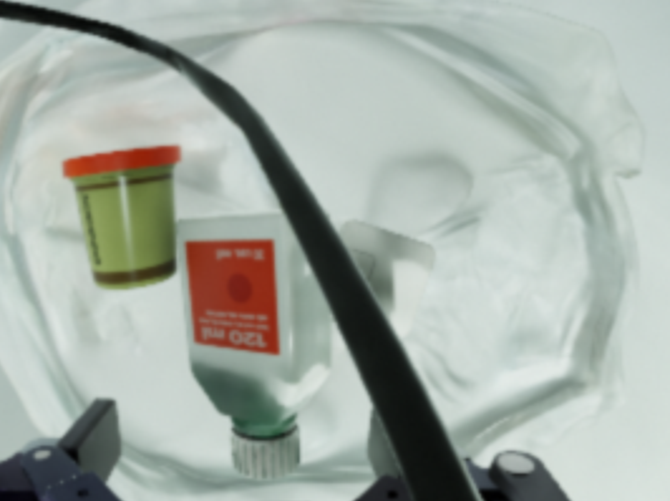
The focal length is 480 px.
- Measured from the camera, is the yellow tub at (129, 212) farther than pixel (535, 492)? (yes/no)
- Yes
- Which is at less depth: pixel (134, 273) or pixel (424, 394)? Tell me briefly.
- Pixel (424, 394), by the look of it.
- Which of pixel (215, 383) and pixel (280, 192) is at the front, depth-wise? Tell me briefly.
- Looks like pixel (280, 192).
- Tell me how far into the scene the white bottle at (288, 338) sits, measured from the camera. Answer in a sentence.
- I'd say 17.0 cm.
